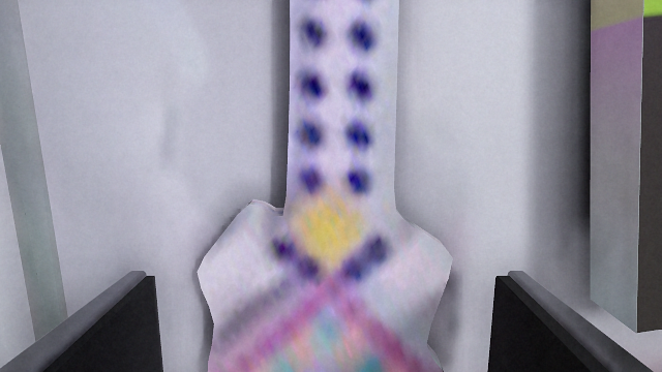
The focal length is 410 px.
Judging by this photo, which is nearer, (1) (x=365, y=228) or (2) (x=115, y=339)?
(2) (x=115, y=339)

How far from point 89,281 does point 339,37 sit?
3.82 inches

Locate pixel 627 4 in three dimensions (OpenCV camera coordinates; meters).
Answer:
(0.063, -0.039, 0.087)

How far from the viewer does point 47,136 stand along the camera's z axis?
0.109m

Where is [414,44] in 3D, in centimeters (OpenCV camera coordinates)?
(2.1, -3.6, 10.5)

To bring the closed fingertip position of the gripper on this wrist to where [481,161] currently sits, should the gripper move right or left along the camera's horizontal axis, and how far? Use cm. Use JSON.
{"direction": "right", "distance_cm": 4.2}

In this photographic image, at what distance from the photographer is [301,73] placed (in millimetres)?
97

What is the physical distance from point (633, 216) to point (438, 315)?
55mm

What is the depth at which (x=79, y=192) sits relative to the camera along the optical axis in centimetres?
11.2

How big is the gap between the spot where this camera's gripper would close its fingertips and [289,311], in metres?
0.013

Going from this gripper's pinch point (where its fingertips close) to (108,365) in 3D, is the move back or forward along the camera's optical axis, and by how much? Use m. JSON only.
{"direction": "back", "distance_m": 0.024}

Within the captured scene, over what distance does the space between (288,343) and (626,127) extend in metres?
0.097

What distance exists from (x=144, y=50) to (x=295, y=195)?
0.054m

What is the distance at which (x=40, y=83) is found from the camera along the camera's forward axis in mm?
106

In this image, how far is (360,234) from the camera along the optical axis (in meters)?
0.105

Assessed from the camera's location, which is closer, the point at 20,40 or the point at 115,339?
the point at 115,339

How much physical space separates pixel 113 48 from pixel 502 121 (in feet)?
0.338

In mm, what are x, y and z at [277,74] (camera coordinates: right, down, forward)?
(-14, -29, 106)

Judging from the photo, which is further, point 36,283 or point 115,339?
point 36,283

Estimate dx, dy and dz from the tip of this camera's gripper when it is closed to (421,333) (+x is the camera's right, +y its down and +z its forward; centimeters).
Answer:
(2.6, 0.5, 1.0)

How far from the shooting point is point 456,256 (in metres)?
0.116

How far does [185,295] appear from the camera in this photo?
0.118m

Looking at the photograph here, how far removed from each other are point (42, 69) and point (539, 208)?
137mm

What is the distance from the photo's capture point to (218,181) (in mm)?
111

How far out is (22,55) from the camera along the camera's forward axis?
10.4cm
